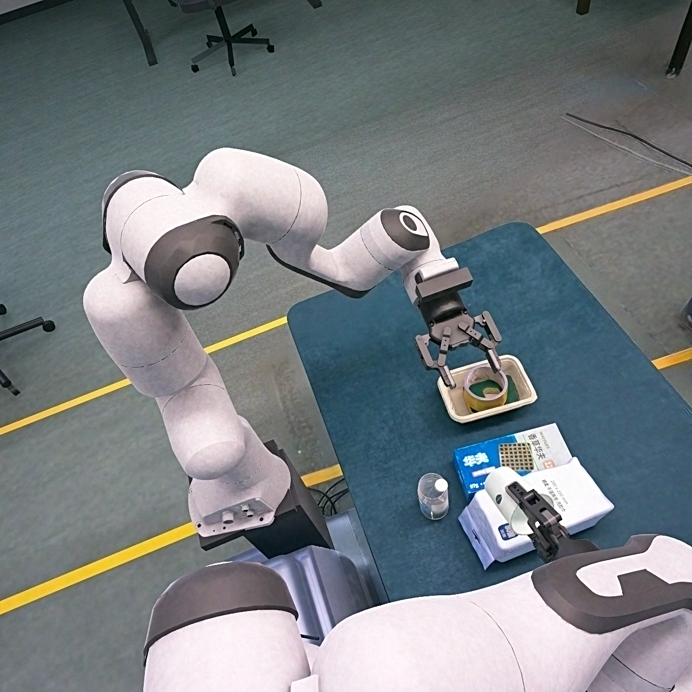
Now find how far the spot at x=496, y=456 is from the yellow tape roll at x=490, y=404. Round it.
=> Roughly 11 cm.
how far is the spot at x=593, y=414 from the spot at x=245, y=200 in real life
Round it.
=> Roughly 87 cm.
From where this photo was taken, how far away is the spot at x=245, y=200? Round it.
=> Roughly 64 cm.
